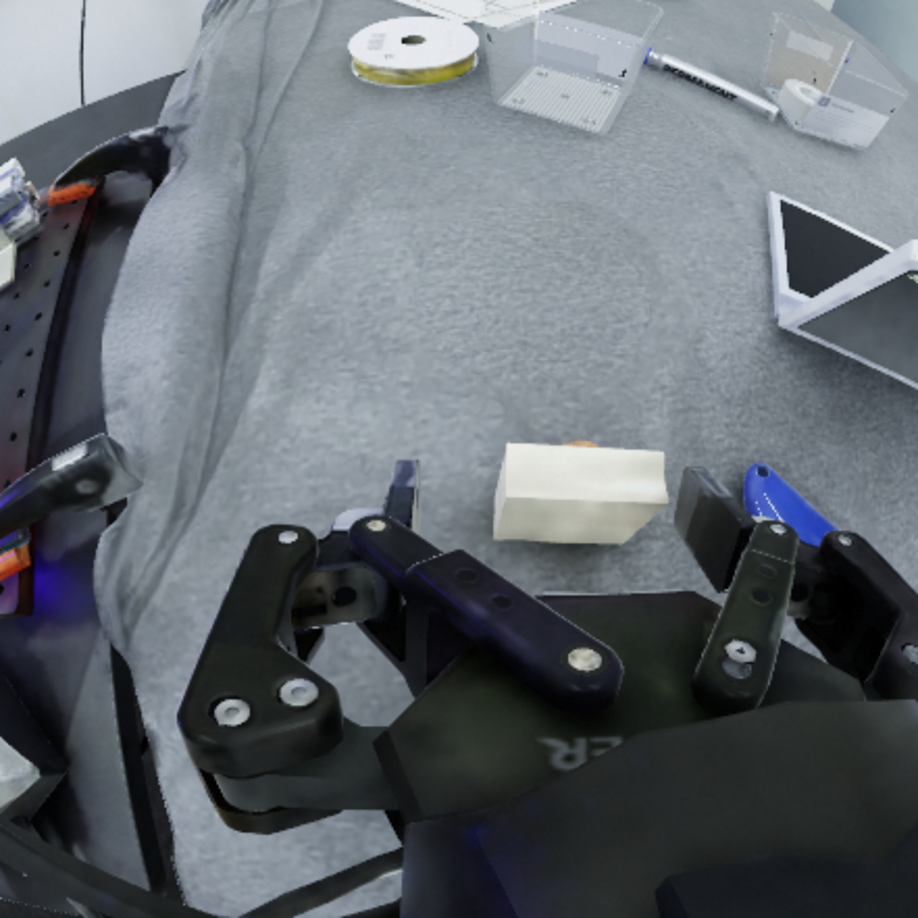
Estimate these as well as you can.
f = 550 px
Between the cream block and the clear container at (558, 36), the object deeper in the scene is the clear container.
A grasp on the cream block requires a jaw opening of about 2.2 inches.
